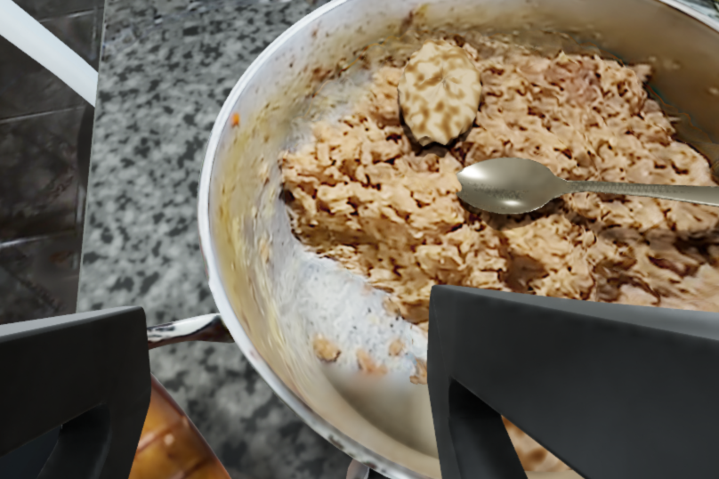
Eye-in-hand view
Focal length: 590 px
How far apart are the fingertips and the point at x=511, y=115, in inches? About 6.6 in.
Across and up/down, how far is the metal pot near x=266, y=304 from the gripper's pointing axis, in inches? 0.6 in left, 1.8 in down.
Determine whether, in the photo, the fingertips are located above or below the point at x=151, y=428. Above.
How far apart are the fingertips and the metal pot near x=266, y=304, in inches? About 4.6 in.
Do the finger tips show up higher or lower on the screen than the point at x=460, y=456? Higher.
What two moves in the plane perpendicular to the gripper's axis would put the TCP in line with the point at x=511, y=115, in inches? 2.9 in right, 0.5 in up.
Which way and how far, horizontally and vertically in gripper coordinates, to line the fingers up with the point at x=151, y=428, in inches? 1.2 in left, 1.4 in down.
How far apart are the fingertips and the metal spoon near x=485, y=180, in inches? About 5.7 in.
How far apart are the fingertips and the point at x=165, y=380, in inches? About 6.7 in.
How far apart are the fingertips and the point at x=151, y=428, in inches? About 2.2 in.
